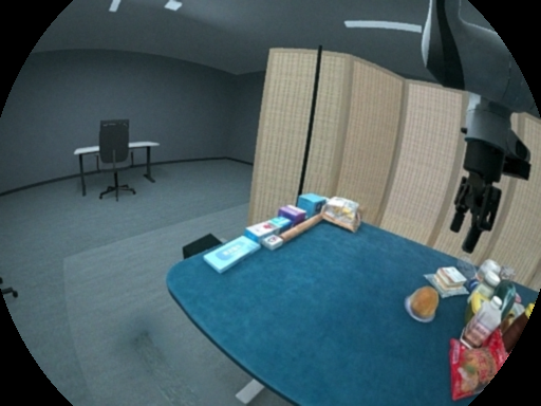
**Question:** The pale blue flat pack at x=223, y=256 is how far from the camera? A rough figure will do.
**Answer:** 41 cm.

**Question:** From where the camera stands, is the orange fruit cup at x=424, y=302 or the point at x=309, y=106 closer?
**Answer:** The orange fruit cup at x=424, y=302.

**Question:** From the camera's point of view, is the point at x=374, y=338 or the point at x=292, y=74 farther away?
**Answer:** The point at x=292, y=74.

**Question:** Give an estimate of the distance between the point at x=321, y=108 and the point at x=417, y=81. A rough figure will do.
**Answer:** 82 cm.

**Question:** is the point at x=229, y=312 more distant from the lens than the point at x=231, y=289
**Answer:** No.

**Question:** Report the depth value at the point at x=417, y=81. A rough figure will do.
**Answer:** 94 cm.

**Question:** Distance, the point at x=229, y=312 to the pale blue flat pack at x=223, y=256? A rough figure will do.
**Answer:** 15 cm.

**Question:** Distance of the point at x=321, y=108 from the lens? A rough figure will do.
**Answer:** 114 cm.

